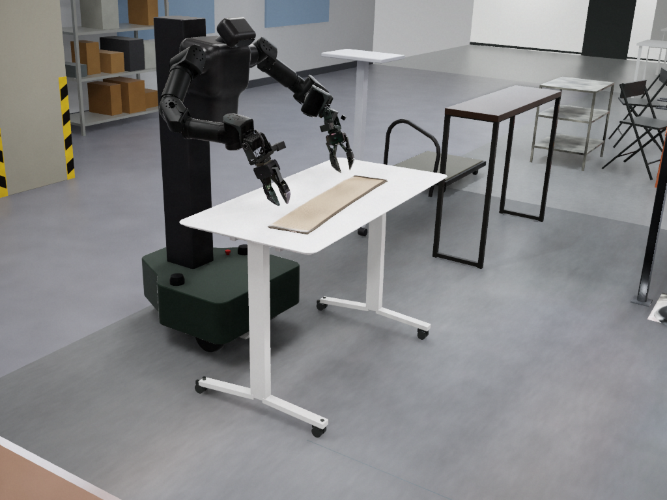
Find the real distance, not the image one, between the surface at column 180, row 328 and the long beige towel @ column 328, row 208. (Unit: feet) Return JSON.
Answer: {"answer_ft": 3.1}
Find the real distance, not the image one, between the surface at column 480, row 459 and the surface at column 162, row 156. (Unit: feet) Return JSON.
Answer: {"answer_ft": 6.3}
Find the real distance, not the image one, between the surface at column 496, row 301 and the surface at column 355, row 379. (Unit: feet) Return JSON.
Answer: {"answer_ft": 3.8}
Find the real distance, not the image one, between the surface at column 173, row 69 and the surface at column 264, row 469. (Unit: feet) Return JSON.
Answer: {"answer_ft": 5.1}
Estimate depth: the long beige towel @ column 328, row 208. (Unit: feet) Return JSON.
Answer: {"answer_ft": 10.1}
Is it the surface at column 180, row 328 or the surface at column 496, row 301 that's closer to the camera? Return JSON.
Answer: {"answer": "surface at column 180, row 328"}
